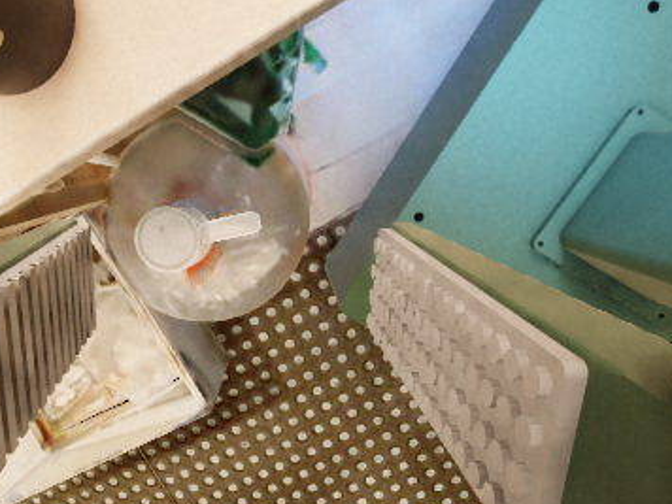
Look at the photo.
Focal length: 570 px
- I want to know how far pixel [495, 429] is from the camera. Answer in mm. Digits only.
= 66
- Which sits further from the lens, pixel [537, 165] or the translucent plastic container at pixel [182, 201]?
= pixel [537, 165]
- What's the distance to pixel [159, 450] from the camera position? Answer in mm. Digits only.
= 1072
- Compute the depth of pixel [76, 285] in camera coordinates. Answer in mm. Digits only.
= 97
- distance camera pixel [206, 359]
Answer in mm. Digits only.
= 910
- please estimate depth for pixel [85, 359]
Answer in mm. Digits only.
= 965
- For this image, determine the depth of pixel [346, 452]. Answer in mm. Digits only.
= 1110
